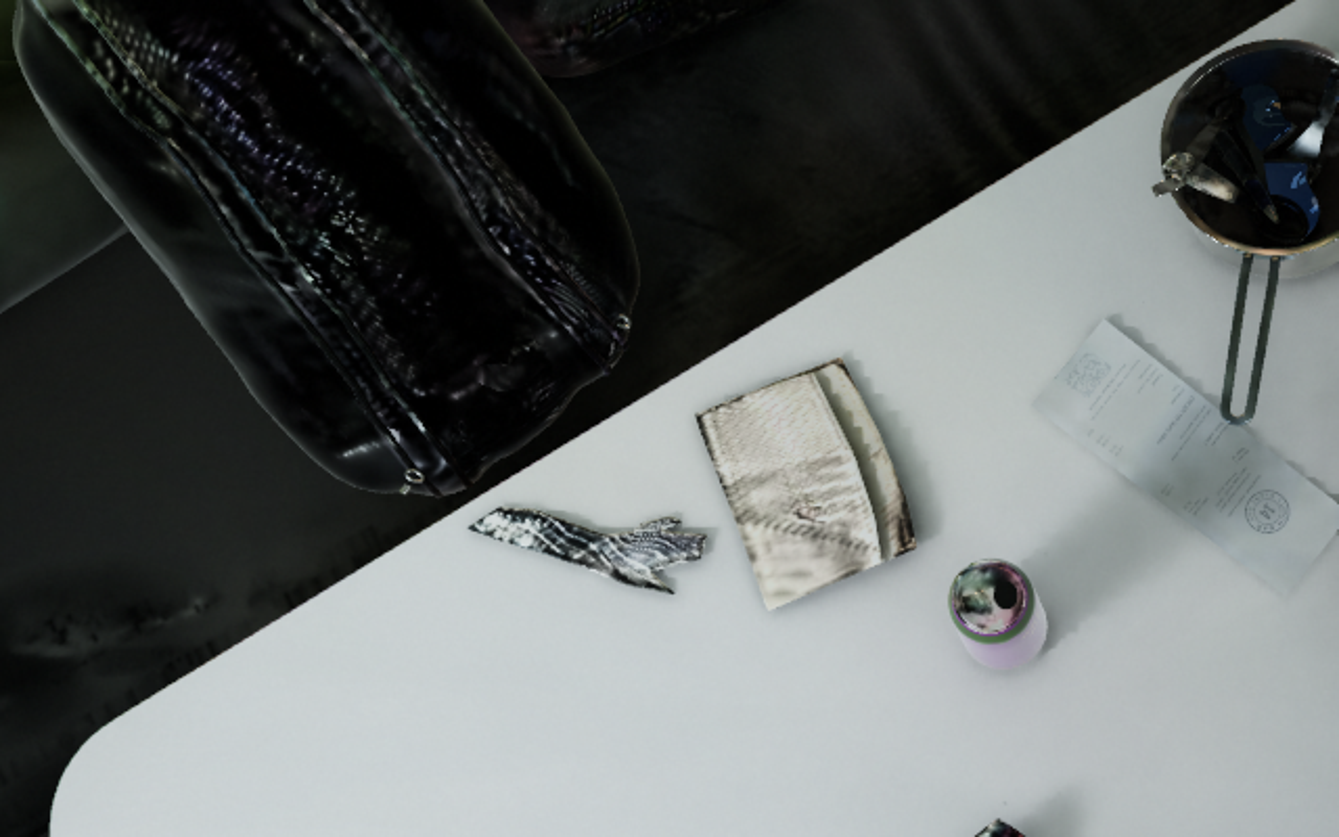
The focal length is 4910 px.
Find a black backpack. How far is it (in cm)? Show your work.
Location: (260, 134)
Endpoints: (179, 292), (512, 41)
Apparent span = √((512 - 179)² + (292 - 41)²) = 417 px
True span ≈ 33.0 cm
Distance = focal length · true span / apparent span = 4910 · 33.0 / 417 = 388.6 cm
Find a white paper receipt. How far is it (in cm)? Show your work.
Location: (1235, 507)
Endpoints: (1067, 362), (1315, 557)
Apparent span = √((1315 - 1067)² + (557 - 362)²) = 315 px
True span ≈ 24.4 cm
Distance = focal length · true span / apparent span = 4910 · 24.4 / 315 = 380.3 cm
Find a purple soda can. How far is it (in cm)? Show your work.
Location: (1013, 630)
Endpoints: (958, 633), (1036, 594)
Apparent span = √((1036 - 958)² + (633 - 594)²) = 87 px
True span ≈ 6.5 cm
Distance = focal length · true span / apparent span = 4910 · 6.5 / 87 = 366.8 cm
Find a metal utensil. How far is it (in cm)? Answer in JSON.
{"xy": [1189, 164], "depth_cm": 369.4}
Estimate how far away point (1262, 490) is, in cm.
373.9
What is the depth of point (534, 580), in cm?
381.8
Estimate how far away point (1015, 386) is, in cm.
379.3
